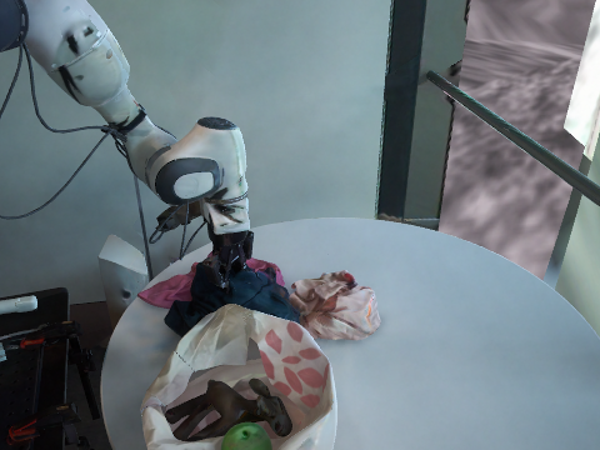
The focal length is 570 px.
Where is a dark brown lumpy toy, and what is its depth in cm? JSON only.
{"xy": [244, 409], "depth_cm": 93.1}
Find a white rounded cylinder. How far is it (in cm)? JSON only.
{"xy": [16, 306], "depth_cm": 118.1}
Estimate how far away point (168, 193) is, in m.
0.93
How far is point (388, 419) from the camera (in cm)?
98.7
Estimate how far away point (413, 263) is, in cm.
140.0
